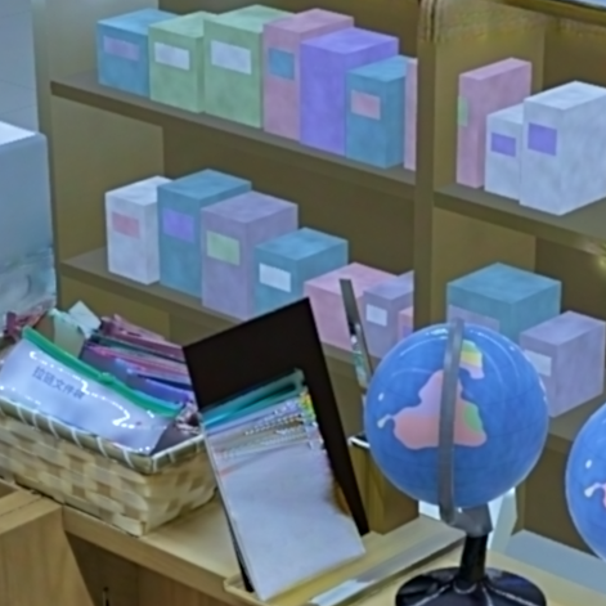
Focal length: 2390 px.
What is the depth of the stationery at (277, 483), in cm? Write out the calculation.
Real size ~ 16.7 cm
Edge pixels: (244, 389), (311, 580)
Size in the image = sqrt((311 - 244)**2 + (580 - 389)**2) = 202 px
Depth = focal length * real size / size in the image = 2390 * 16.7 / 202 = 197.6 cm
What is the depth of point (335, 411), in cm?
204.0
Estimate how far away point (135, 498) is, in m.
2.056
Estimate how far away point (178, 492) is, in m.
2.075
